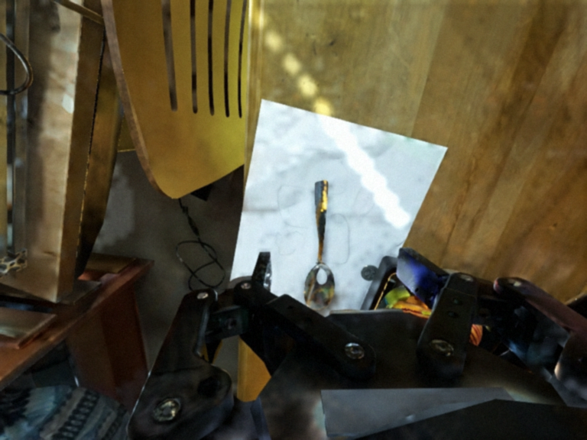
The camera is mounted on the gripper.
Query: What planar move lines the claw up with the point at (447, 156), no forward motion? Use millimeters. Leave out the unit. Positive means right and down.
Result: [155, -64]
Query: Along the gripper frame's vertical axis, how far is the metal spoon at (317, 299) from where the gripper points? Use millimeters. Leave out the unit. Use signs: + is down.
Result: 134
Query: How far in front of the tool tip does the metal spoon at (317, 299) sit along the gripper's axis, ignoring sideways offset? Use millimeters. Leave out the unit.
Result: 136
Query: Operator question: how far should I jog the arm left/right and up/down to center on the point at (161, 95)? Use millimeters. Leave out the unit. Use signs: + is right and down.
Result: [-169, -130]
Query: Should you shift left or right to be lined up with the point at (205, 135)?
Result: left
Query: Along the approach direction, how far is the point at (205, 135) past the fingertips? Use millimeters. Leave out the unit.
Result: 215
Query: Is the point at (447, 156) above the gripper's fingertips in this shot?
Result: yes
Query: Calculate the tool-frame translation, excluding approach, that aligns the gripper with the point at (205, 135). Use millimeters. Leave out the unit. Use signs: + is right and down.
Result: [-148, -92]
